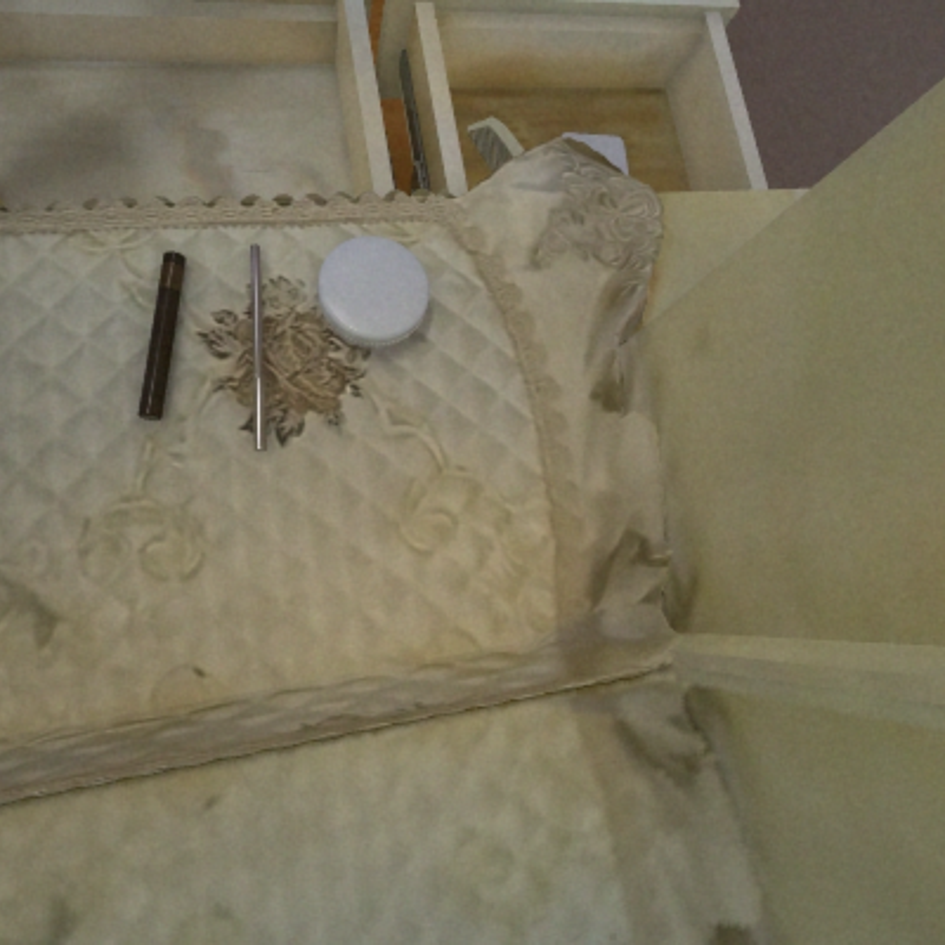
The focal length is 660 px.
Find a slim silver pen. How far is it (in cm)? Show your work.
Position in the image: (263, 426)
Opposite edges: (256, 243), (260, 451)
Apparent span = sqrt((260 - 256)^2 + (451 - 243)^2) = 208 px
Real span ≈ 15.0 cm
Distance = focal length * real span / apparent span = 660 * 15.0 / 208 = 47.6 cm
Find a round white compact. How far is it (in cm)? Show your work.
Position in the image: (365, 272)
Opposite edges: (317, 291), (429, 291)
Apparent span = 429 - 317 = 112 px
Real span ≈ 7.7 cm
Distance = focal length * real span / apparent span = 660 * 7.7 / 112 = 45.4 cm
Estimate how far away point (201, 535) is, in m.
0.425
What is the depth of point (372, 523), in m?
0.448
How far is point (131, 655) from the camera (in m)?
0.403
